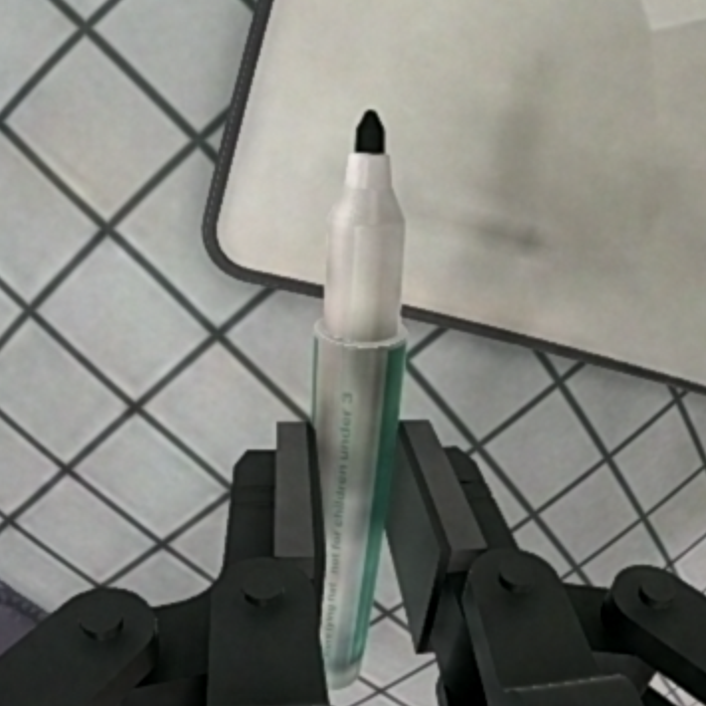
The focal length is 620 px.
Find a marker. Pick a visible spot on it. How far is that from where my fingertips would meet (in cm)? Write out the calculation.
Where the fingertips would meet: at (352, 485), depth ≈ 10.7 cm
Marker: at (341, 343), depth ≈ 9.3 cm
Ahead = object depth - fingertip depth = 9.3 - 10.7 = -1.4 cm
Right of the fingertips ≈ -0.4 cm
Down from the fingertips ≈ -2.5 cm
Distance = √(ahead² + right² + down²) = √((-1.4)² + (-0.4)² + (-2.5)²) = 2.9 cm
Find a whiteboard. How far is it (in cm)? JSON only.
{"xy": [645, 193], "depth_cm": 17.0}
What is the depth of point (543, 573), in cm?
6.9
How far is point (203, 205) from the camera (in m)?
0.175
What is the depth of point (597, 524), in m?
0.234
